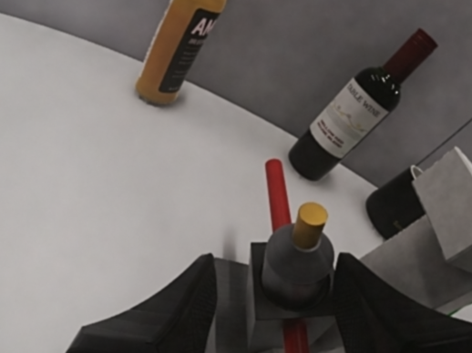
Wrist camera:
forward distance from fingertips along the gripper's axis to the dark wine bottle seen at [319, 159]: 25.4cm.
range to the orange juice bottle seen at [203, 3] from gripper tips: 24.8cm.
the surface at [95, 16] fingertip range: 39.6cm.
